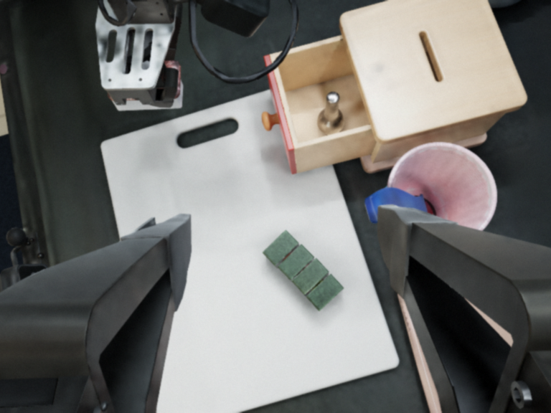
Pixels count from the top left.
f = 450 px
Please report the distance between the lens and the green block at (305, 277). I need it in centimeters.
48.5
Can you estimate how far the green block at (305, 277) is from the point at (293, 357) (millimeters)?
96
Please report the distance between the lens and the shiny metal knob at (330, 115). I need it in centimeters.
51.6
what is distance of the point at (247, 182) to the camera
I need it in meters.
0.552
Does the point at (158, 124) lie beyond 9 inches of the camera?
Yes
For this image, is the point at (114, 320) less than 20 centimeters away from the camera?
Yes
